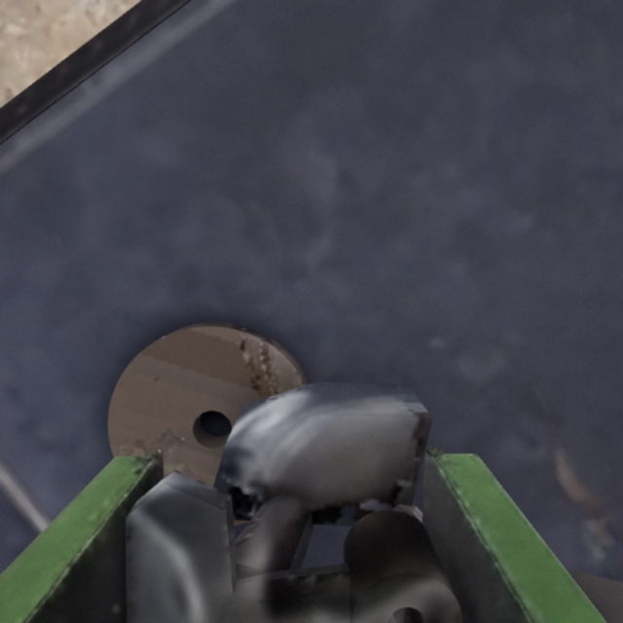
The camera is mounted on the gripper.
- Tell me the distance from the viewpoint to the spot at (308, 369). Use cm.
- 14.7cm
- Camera distance of the spot at (243, 9) (cm)?
- 13.3cm
- How much distance separates the camera from the spot at (259, 78) (cm)?
- 13.6cm
- How far back from the lens is the spot at (142, 151) (cm)?
- 13.8cm
